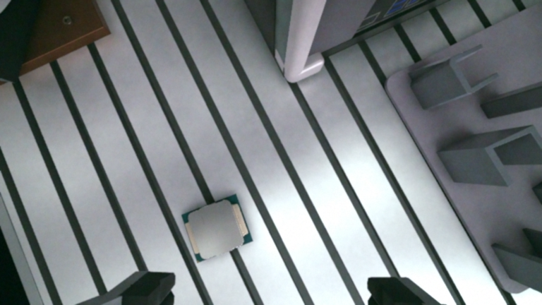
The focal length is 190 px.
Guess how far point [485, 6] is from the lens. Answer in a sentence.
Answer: Relative to the camera, point [485, 6] sits at a depth of 0.189m.
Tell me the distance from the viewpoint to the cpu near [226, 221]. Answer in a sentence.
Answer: In this image, the depth of the cpu near [226, 221] is roughly 0.167m.
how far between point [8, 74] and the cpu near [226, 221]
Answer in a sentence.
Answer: The distance separating point [8, 74] and the cpu near [226, 221] is roughly 0.232m.
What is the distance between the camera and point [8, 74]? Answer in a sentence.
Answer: The distance between the camera and point [8, 74] comes out to 0.166m.
